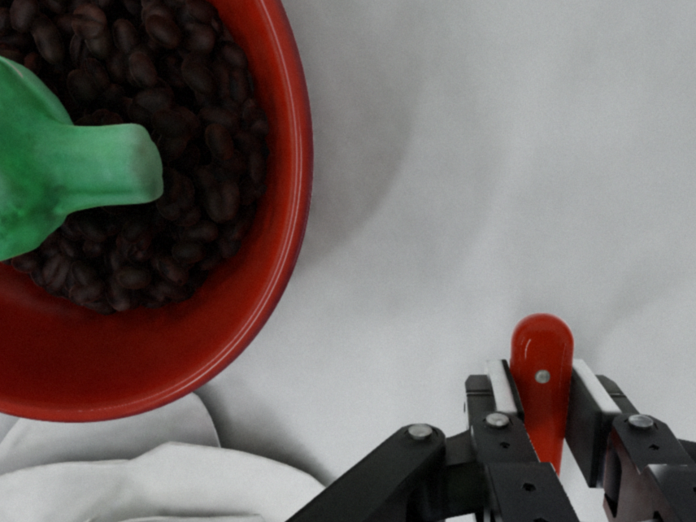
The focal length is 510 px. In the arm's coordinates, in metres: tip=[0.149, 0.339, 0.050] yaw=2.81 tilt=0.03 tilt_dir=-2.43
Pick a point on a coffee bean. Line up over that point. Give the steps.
Coffee bean: at (46, 35)
Going straight down, the gripper lands at: (512, 347)
Error right in the picture ≈ -0.145 m
Error up in the picture ≈ 0.111 m
Picture right, in the arm's axes = (cos(yaw), sin(yaw)) = (cos(2.81), sin(2.81)) = (-0.946, 0.326)
Picture up, in the arm's axes = (-sin(yaw), cos(yaw)) = (-0.326, -0.946)
Move = error right × picture right + error up × picture up = -0.145 × (-0.946, 0.326) + 0.111 × (-0.326, -0.946) = (0.101, -0.152) m
Goal = tip + move = (0.149, 0.339) + (0.101, -0.152) = (0.250, 0.187) m
Distance to move = √(0.101² + (-0.152)²) = 0.182 m
Lined up before the move (within 0.02 m)? 0.182 ≥ 0.02, so no
